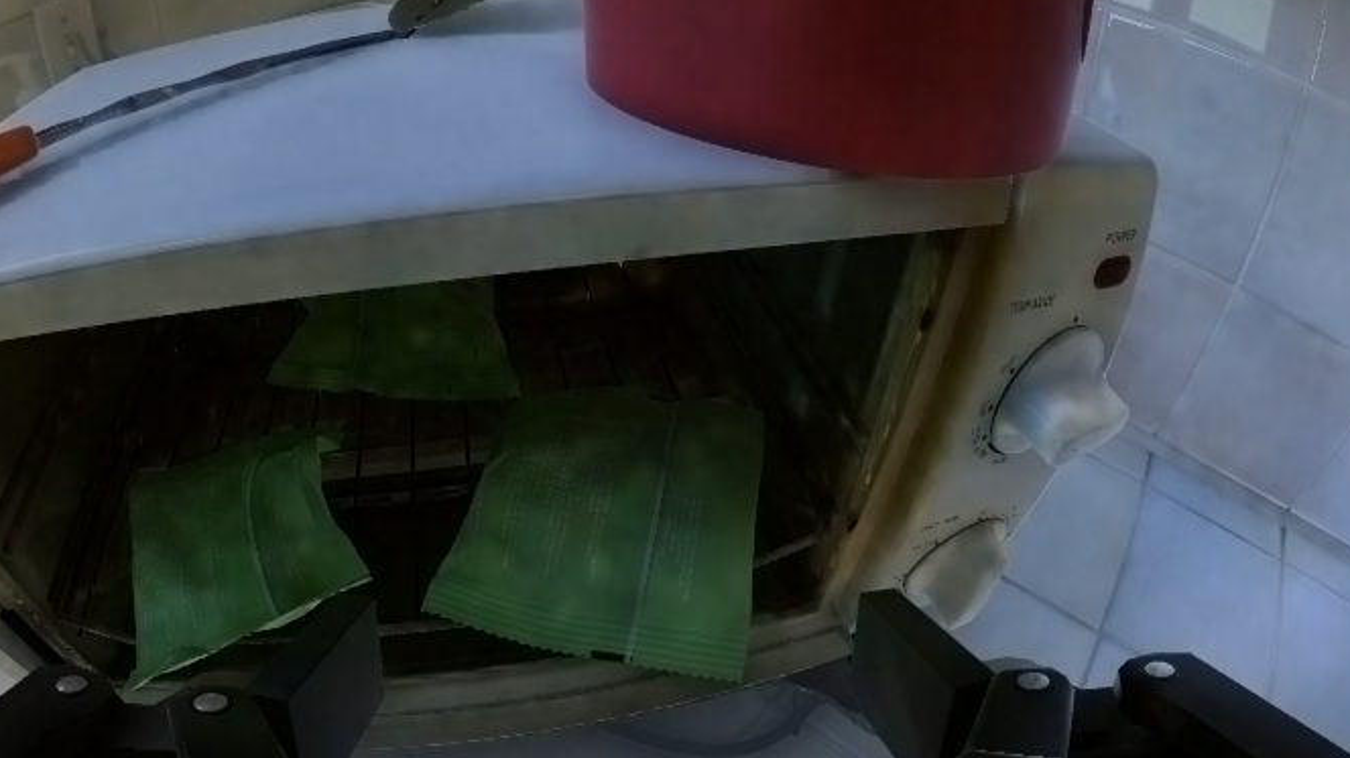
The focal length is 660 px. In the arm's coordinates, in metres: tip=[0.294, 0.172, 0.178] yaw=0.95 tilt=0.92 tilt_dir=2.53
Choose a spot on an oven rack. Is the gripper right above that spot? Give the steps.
Oven rack: pixel (78, 622)
Where the gripper would land: (615, 750)
Error right in the image ≈ -0.172 m
Error up in the image ≈ 0.003 m
Image right, in the arm's axes = (cos(yaw), sin(yaw)) = (cos(0.95), sin(0.95)) = (0.582, 0.813)
Image up, in the arm's axes = (-sin(yaw), cos(yaw)) = (-0.813, 0.582)
Move = error right * image right + error up * image up = -0.172 * (0.582, 0.813) + 0.003 * (-0.813, 0.582) = (-0.103, -0.138) m
Target = tip + move = (0.294, 0.172) + (-0.103, -0.138) = (0.191, 0.034) m
Length of the move = sqrt((-0.103)^2 + (-0.138)^2) = 0.172 m
Lined up (within 0.02 m)? 0.172 >= 0.02, so no
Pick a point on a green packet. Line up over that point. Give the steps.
Green packet: pixel (202, 531)
Where the gripper would land: (615, 750)
Error right in the image ≈ -0.125 m
Error up in the image ≈ 0.039 m
Image right, in the arm's axes = (cos(yaw), sin(yaw)) = (cos(0.95), sin(0.95)) = (0.582, 0.813)
Image up, in the arm's axes = (-sin(yaw), cos(yaw)) = (-0.813, 0.582)
Move = error right * image right + error up * image up = -0.125 * (0.582, 0.813) + 0.039 * (-0.813, 0.582) = (-0.104, -0.079) m
Target = tip + move = (0.294, 0.172) + (-0.104, -0.079) = (0.190, 0.093) m
Length of the move = sqrt((-0.104)^2 + (-0.079)^2) = 0.131 m
Lined up to begin with (within 0.02 m)? 0.131 >= 0.02, so no
